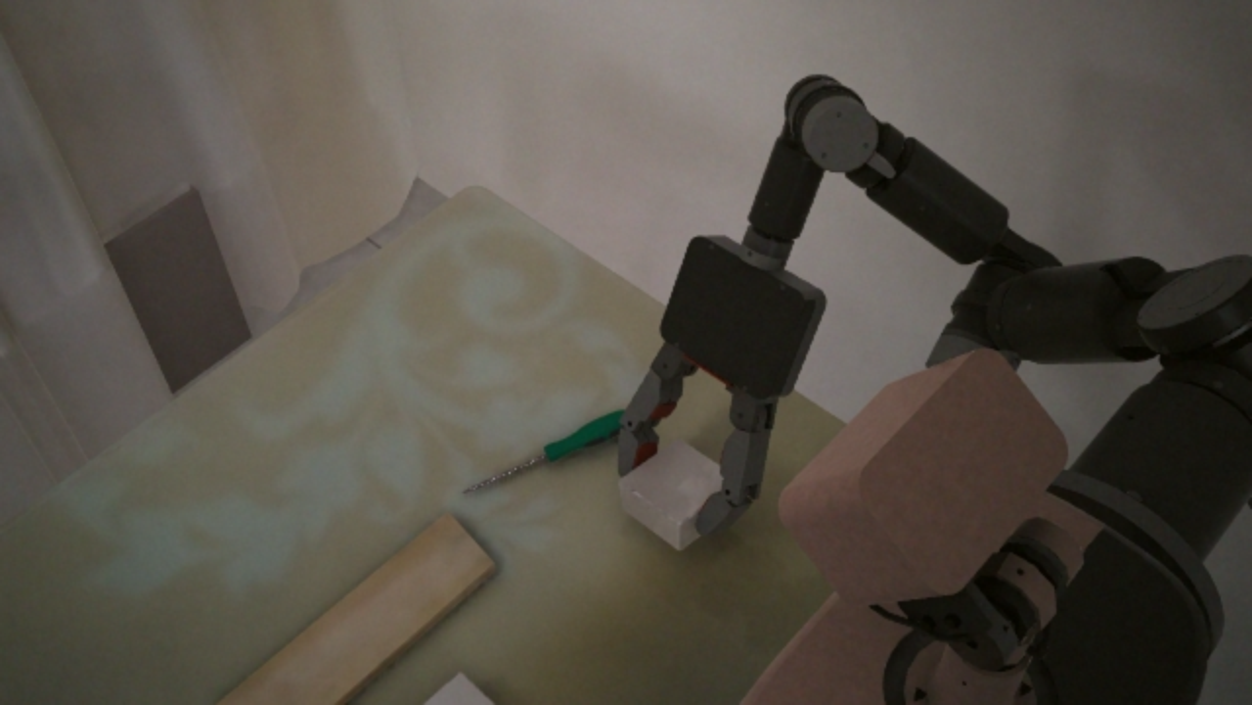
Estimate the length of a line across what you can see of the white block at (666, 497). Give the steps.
True size ≈ 9.5 cm
Edges: (645, 526), (699, 452)
Apparent size = √((699 − 645)² + (526 − 452)²) = 92 px
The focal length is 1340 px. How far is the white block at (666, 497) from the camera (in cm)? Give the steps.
Depth = focal length × true size / apparent size = 1340 × 9.5 / 92 = 138.4 cm
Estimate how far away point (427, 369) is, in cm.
154.9
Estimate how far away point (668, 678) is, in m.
1.297
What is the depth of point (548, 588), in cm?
136.3
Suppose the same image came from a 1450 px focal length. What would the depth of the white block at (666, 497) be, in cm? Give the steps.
Depth = focal length × true size / apparent size = 1450 × 9.5 / 92 = 149.7 cm
